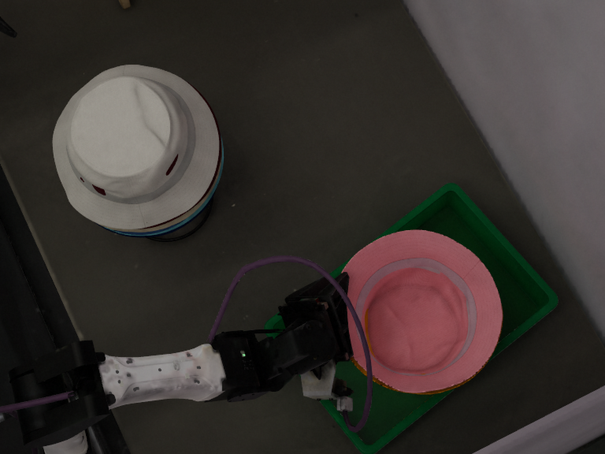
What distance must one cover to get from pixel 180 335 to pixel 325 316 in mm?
312

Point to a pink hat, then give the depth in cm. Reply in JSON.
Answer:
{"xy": [381, 283], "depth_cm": 181.5}

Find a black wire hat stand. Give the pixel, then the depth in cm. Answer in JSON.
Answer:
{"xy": [210, 208], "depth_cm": 191.2}

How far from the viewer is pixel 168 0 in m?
2.036

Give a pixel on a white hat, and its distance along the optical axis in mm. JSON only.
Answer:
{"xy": [104, 132], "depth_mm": 1600}

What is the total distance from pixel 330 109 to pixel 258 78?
130 millimetres

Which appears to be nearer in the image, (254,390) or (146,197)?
(254,390)

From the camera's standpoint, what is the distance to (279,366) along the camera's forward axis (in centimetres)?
153.6

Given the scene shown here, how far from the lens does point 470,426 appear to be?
1802 mm

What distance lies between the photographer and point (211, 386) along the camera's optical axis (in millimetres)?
1492

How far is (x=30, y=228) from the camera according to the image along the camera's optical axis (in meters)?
1.913

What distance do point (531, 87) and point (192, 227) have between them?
58.1 centimetres

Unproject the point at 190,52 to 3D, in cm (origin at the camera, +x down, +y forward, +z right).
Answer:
(-29.0, 200.5, -18.7)

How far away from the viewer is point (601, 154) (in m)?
1.545

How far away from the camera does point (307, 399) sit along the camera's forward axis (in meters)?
1.820

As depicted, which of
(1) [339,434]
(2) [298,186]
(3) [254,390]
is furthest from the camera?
(2) [298,186]

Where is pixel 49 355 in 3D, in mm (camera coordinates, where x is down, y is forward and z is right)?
(150, 1404, -295)

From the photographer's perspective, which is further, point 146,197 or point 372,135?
point 372,135

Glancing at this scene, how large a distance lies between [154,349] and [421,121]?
1.849 feet

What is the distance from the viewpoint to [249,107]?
1.971 meters
